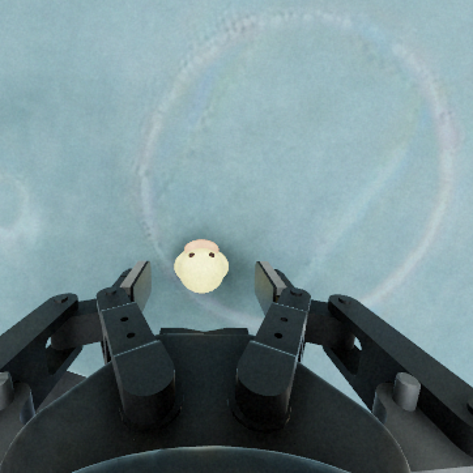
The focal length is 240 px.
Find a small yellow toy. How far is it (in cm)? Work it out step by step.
Position in the image: (199, 263)
Edge pixels: (184, 249), (219, 284)
Apparent size = sqrt((219 - 184)**2 + (284 - 249)**2) = 49 px
Physical size ~ 3.2 cm
Distance from the camera = focal length * physical size / apparent size = 240 * 3.2 / 49 = 15.7 cm
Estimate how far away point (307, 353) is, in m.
0.197
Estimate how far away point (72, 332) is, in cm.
9.8
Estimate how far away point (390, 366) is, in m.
0.071
